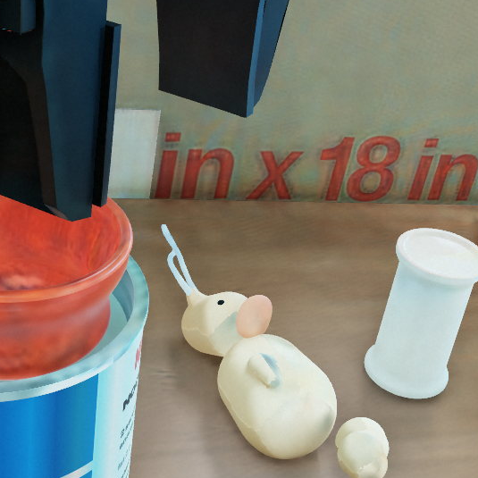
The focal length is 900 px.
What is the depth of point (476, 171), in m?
0.422
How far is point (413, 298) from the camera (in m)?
0.283
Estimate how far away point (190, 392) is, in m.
0.286
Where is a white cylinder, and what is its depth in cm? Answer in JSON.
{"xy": [440, 284], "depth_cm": 27.5}
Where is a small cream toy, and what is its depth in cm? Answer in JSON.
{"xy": [277, 397], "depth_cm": 25.2}
